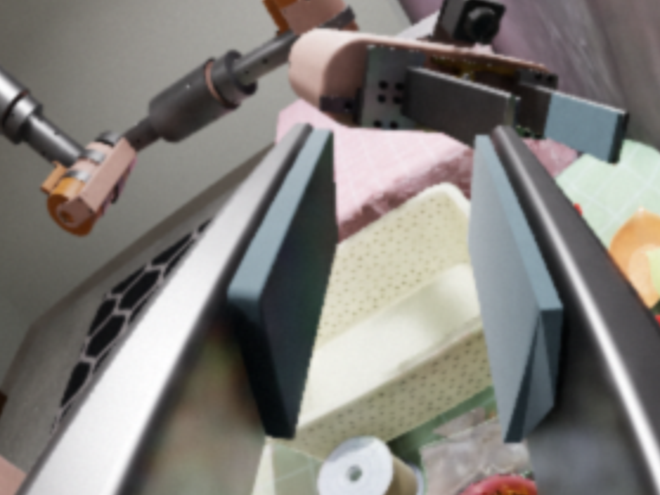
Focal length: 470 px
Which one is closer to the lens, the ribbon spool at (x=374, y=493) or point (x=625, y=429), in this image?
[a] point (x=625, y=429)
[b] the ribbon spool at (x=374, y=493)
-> a
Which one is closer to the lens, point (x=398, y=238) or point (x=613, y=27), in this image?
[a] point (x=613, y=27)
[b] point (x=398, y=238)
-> a
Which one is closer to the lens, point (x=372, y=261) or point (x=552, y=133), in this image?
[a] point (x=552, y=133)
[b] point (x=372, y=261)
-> a
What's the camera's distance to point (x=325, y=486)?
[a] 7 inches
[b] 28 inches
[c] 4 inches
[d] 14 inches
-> d
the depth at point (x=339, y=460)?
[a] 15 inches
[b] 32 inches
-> a
